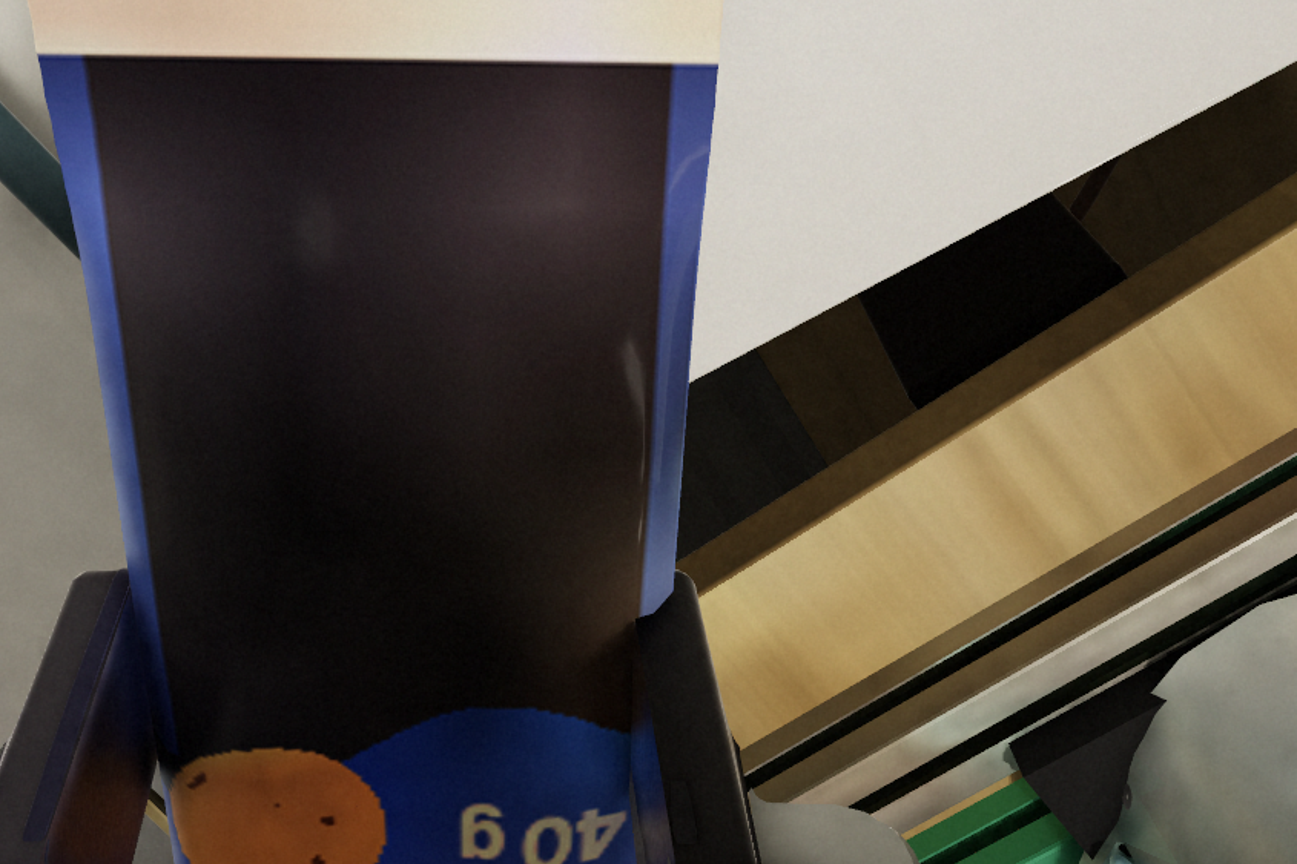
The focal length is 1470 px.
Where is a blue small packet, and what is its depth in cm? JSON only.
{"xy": [496, 289], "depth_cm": 11.5}
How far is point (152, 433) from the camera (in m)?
0.122
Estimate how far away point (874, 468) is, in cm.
50.6
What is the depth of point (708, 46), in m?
0.109
